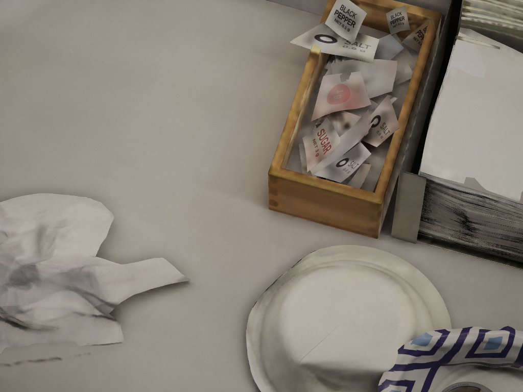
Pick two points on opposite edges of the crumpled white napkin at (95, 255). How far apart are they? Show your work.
True size ≈ 11.2 cm
Edge pixels: (95, 200), (95, 344)
Size in the image = 344 - 200 = 144 px
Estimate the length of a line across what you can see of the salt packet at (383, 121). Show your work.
True size ≈ 3.3 cm
Edge pixels: (367, 142), (394, 110)
Size in the image = √((394 - 367)² + (142 - 110)²) = 42 px
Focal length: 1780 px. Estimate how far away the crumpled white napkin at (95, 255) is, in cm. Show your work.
Depth = focal length × true size / size in the image = 1780 × 11.2 / 144 = 138.4 cm
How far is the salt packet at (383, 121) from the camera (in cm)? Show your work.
Depth = focal length × true size / size in the image = 1780 × 3.3 / 42 = 139.9 cm
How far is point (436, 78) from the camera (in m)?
1.431
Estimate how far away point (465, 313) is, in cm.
135.4
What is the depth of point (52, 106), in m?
1.439
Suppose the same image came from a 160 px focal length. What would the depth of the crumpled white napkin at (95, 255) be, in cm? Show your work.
Depth = focal length × true size / size in the image = 160 × 11.2 / 144 = 12.4 cm
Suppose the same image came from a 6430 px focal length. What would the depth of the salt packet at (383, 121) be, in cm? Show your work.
Depth = focal length × true size / size in the image = 6430 × 3.3 / 42 = 505.2 cm
